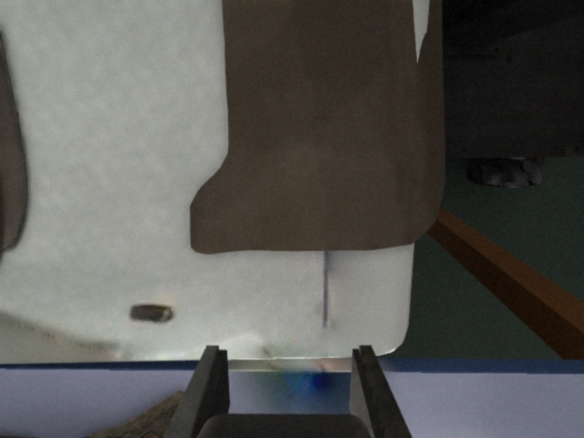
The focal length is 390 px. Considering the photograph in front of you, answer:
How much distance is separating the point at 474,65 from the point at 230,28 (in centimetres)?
62.2

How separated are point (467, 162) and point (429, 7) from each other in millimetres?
869

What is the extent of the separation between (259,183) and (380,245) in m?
0.099

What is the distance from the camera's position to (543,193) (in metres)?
1.062

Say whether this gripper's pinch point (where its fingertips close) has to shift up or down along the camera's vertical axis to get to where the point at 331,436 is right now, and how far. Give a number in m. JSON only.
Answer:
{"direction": "up", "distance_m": 0.027}

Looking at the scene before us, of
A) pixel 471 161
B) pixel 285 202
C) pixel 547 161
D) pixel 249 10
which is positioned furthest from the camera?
pixel 547 161

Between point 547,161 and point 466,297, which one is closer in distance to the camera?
point 547,161

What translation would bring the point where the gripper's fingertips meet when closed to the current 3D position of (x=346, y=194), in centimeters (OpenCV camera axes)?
(4.0, -7.2, 14.4)

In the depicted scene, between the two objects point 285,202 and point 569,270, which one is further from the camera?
point 569,270

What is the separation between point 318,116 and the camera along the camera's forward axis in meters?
0.264

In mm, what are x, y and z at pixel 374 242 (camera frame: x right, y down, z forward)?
(61, 17, 289)

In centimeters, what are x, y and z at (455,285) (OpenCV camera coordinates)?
(47.4, 19.1, 113.6)

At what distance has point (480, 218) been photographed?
108.0 centimetres

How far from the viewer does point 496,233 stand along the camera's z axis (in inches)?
43.00

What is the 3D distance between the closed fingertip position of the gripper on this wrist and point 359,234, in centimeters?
16.6

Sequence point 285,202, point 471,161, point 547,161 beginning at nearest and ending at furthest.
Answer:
point 285,202 → point 471,161 → point 547,161

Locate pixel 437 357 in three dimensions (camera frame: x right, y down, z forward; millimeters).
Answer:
(446, 424, 1203)

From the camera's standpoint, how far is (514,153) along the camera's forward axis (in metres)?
0.764

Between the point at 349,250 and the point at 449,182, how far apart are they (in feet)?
2.816

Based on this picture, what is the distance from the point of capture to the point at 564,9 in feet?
1.442

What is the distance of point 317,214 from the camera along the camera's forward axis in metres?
0.283

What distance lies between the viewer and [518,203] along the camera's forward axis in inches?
42.06

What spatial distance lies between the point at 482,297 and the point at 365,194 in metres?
1.034

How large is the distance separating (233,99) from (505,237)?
1.057m

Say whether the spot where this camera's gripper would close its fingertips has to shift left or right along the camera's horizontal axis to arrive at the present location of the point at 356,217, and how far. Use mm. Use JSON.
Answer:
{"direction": "right", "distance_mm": 48}

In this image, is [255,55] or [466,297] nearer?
[255,55]

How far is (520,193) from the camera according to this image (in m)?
1.061
